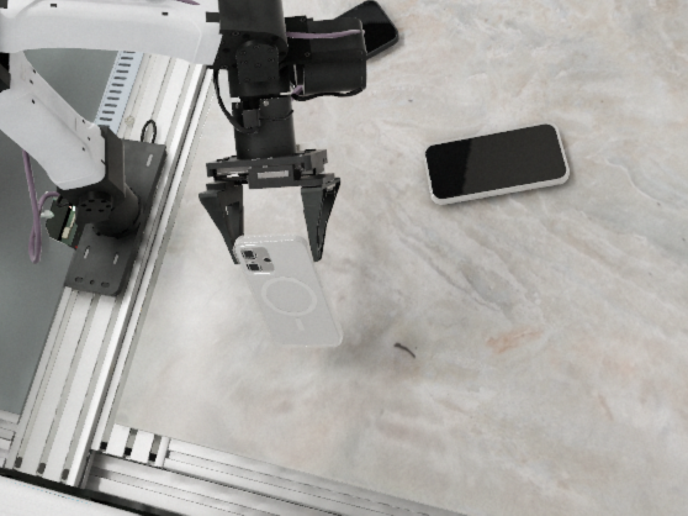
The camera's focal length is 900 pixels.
So how long's the black phone near x=517, y=152? 145 mm
